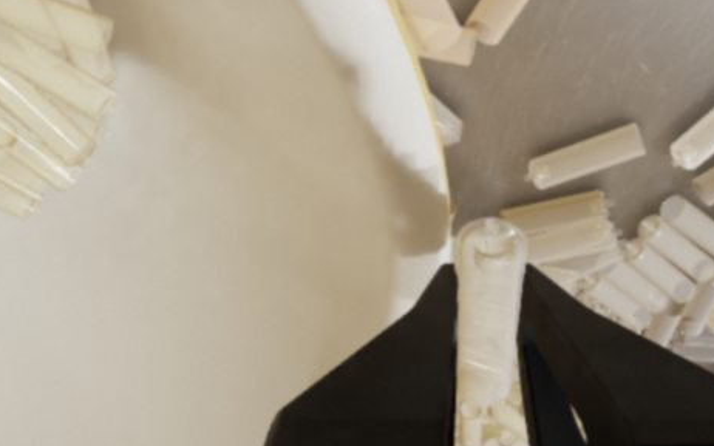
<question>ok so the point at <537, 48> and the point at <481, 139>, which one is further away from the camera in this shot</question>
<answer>The point at <481, 139></answer>
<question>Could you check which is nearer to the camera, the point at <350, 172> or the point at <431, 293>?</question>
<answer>The point at <431, 293></answer>
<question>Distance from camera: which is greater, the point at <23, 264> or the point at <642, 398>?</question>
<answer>The point at <23, 264></answer>
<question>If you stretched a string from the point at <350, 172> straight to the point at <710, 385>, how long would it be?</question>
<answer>112 millimeters</answer>
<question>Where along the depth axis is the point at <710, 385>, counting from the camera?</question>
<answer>80 millimeters</answer>
